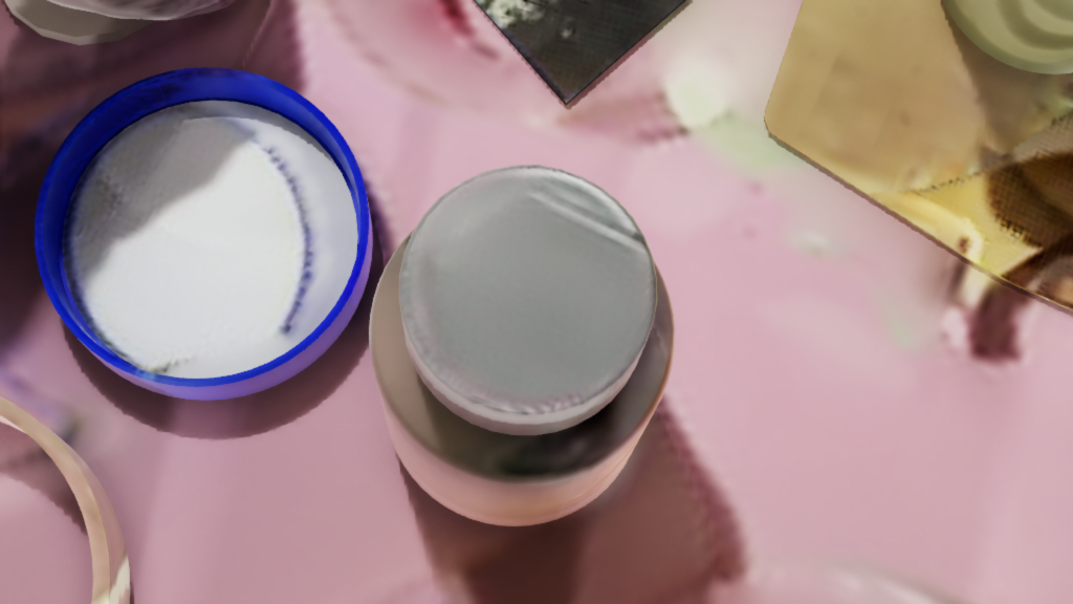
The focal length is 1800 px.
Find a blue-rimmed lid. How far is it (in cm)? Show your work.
Location: (230, 224)
Edge pixels: (91, 110), (321, 354)
Size in pixels = √((321 − 91)² + (354 − 110)²) = 335 px
Actual size ≈ 7.5 cm
Distance from the camera = focal length × actual size / size in pixels = 1800 × 7.5 / 335 = 40.3 cm
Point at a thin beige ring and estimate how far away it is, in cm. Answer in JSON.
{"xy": [102, 518], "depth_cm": 37.2}
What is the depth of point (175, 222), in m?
0.41
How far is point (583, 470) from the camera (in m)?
0.33
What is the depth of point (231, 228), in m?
0.41
